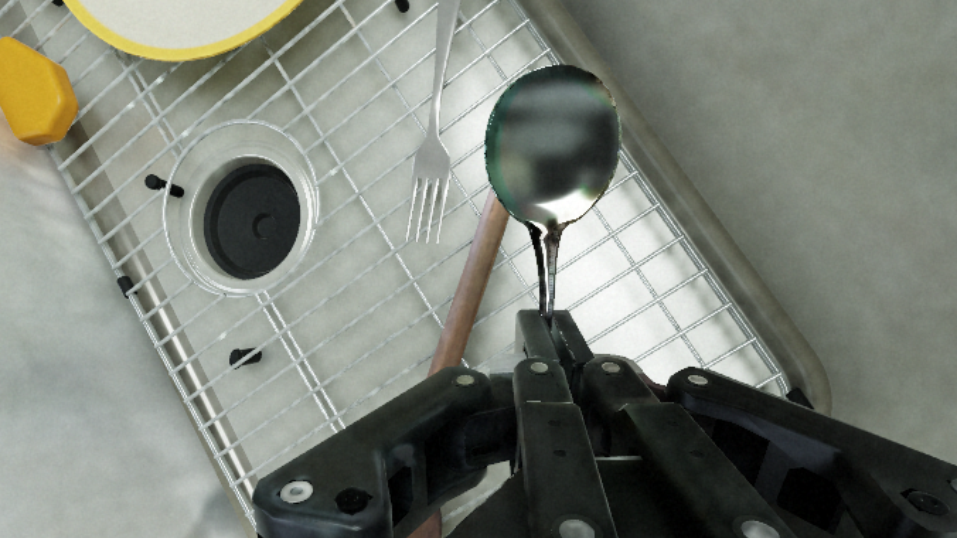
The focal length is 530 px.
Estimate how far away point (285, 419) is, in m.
0.414
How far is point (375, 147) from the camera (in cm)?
39.6
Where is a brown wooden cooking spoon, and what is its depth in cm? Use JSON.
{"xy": [474, 281], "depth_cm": 33.5}
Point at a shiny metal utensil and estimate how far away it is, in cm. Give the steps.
Location: (571, 115)
Edge pixels: (484, 165), (591, 209)
Span in pixels = sqrt((591 - 484)^2 + (209 - 165)^2) = 116 px
Actual span: about 3.5 cm
Distance = focal length * actual span / span in pixels = 530 * 3.5 / 116 = 16.0 cm
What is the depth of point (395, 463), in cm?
10.1
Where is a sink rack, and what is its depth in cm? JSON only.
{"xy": [125, 288], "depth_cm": 40.8}
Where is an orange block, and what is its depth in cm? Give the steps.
Location: (26, 77)
Edge pixels: (7, 37), (59, 140)
Span in pixels = sqrt((59 - 7)^2 + (140 - 37)^2) = 115 px
Actual span: about 8.5 cm
Distance = focal length * actual span / span in pixels = 530 * 8.5 / 115 = 39.2 cm
